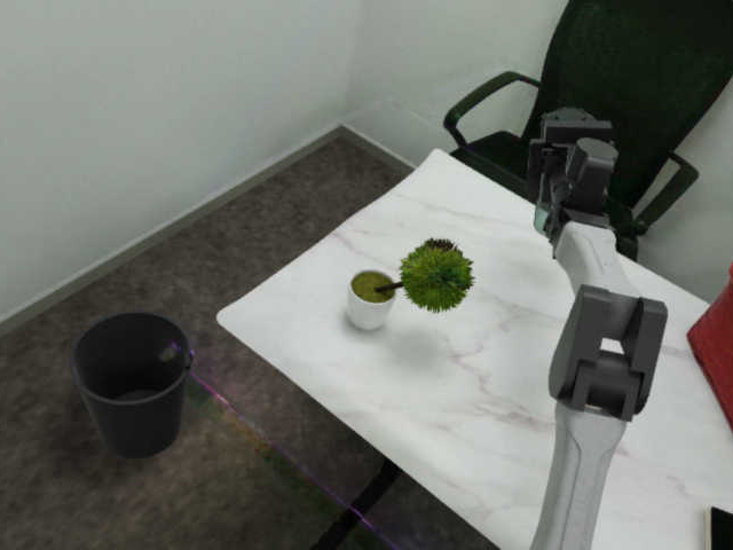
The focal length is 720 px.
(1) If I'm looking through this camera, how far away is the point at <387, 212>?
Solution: 1.35 metres
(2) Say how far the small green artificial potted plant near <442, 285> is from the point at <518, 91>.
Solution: 1.35 metres
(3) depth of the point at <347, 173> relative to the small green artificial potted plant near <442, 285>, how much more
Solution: 1.59 metres
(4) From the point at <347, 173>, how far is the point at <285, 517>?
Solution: 1.32 metres
